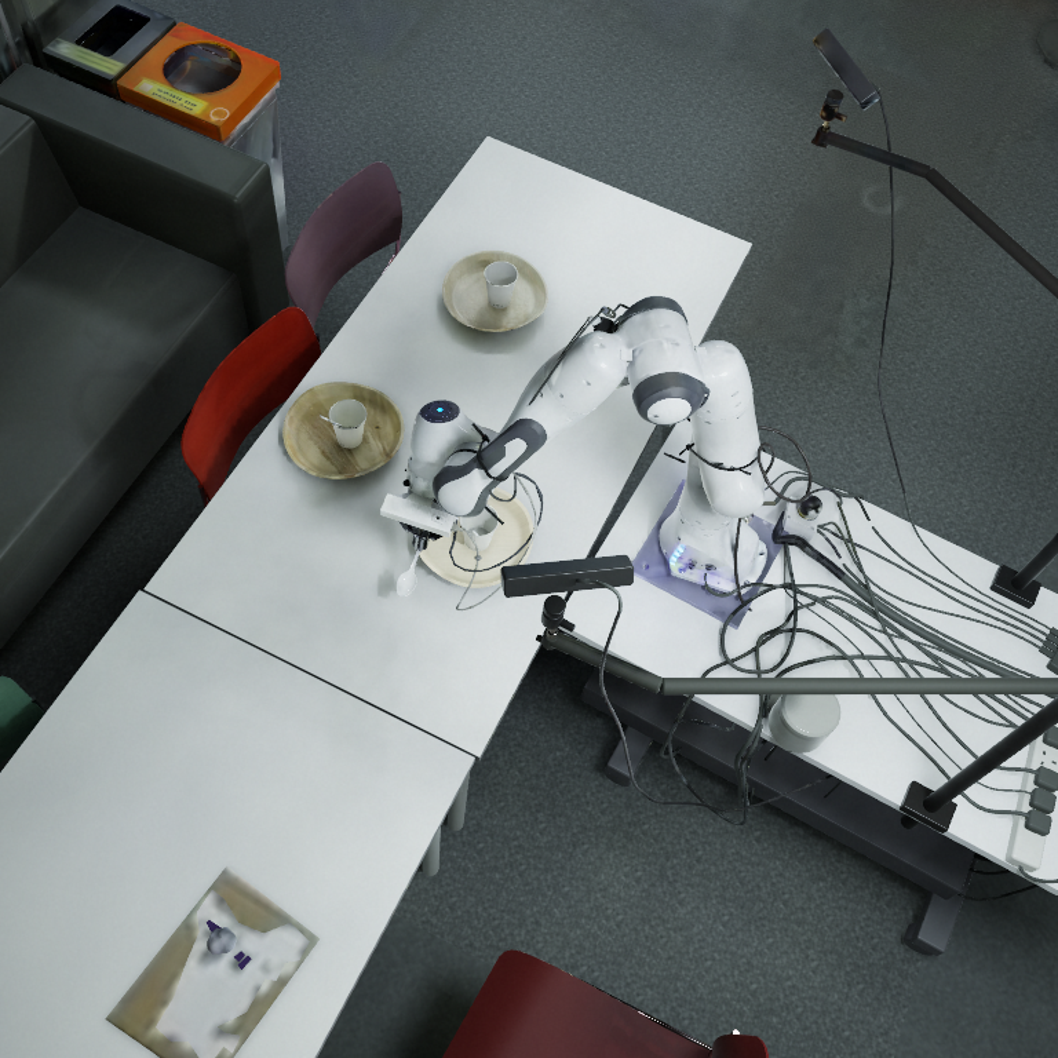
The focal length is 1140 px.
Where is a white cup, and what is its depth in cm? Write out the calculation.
Position in the image: (342, 413)
Opposite edges: (347, 399), (347, 447)
Apparent size = 447 - 399 = 48 px
Physical size ≈ 10.3 cm
Depth = focal length · physical size / apparent size = 1140 · 10.3 / 48 = 244.6 cm
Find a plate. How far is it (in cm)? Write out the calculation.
Position in the image: (462, 295)
Opposite edges: (442, 291), (547, 291)
Apparent size = 547 - 442 = 105 px
Physical size ≈ 24.8 cm
Depth = focal length · physical size / apparent size = 1140 · 24.8 / 105 = 269.3 cm
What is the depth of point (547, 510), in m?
2.425
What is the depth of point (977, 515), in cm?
340.0
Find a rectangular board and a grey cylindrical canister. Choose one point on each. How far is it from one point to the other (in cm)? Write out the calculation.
Rectangular board: at (239, 967), depth ≈ 192.1 cm
Grey cylindrical canister: at (795, 732), depth ≈ 209.4 cm
Gap in the image plane ≈ 104.2 cm
Depth gap = 209.4 - 192.1 = 17.3 cm
Straight-line distance = √(gap in the image plane² + depth gap²) = √(104.2² + 17.3²) = 105.6 cm
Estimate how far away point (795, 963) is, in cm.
271.5
